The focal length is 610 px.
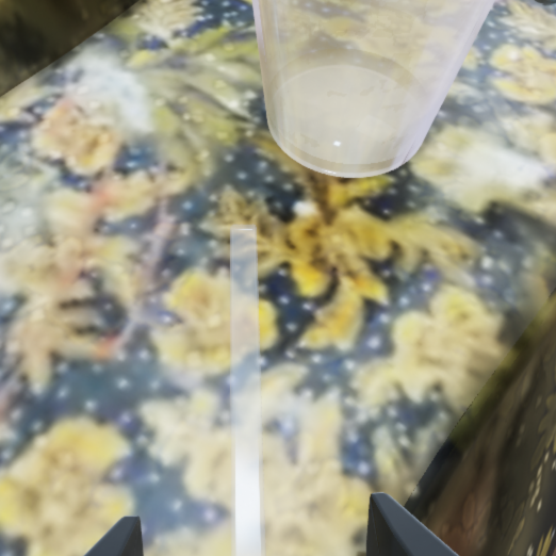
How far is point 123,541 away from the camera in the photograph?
93 mm

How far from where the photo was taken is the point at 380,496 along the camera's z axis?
0.103 metres

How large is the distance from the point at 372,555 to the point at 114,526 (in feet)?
0.142

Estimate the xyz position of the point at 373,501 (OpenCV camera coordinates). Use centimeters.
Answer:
(1.6, 3.7, 10.3)

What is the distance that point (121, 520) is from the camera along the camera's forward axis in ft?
0.333

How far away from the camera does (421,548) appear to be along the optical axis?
8.3 cm

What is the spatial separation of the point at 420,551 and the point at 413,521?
0.010 meters

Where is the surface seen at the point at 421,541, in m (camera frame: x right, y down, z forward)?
(0.020, 0.036, 0.085)

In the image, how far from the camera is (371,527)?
0.105 metres

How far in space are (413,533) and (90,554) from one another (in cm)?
4.7

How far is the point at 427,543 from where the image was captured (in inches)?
3.31

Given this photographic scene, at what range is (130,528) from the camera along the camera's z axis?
0.098 m

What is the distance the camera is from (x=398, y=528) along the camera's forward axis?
0.089 metres

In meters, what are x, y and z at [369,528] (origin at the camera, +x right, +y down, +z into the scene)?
(0.016, 0.044, 0.107)

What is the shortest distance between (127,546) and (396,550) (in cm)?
4.1

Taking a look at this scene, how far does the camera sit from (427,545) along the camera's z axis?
8.3cm
